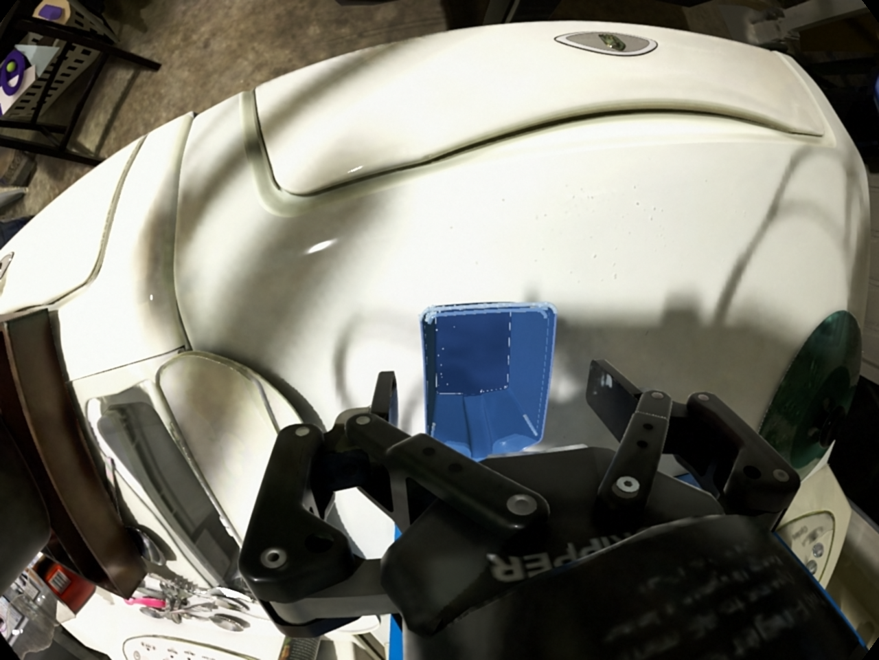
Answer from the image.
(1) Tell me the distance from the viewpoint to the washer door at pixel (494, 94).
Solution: The photo places the washer door at pixel (494, 94) at a depth of 0.192 metres.
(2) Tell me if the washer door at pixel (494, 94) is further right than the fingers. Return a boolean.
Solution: True
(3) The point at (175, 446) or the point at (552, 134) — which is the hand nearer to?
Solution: Considering the point at (175, 446) and the point at (552, 134), the one nearest the gripper tips turns out to be the point at (552, 134).
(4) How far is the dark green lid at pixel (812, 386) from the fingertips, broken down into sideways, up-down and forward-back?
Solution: Reaching the dark green lid at pixel (812, 386) means the fingers travel 0.347 metres to the right, 0.052 metres down and 0.025 metres forward.
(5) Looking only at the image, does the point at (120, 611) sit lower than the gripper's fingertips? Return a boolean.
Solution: True.
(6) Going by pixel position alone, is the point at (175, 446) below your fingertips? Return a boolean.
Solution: True.
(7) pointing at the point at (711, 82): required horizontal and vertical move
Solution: To face the point at (711, 82) head-on, the hand should translate 0.195 metres to the right and 0.199 metres up.
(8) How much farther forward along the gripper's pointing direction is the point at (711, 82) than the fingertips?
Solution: Along where the gripper points, the separation between its tips and the point at (711, 82) is 0.072 metres.
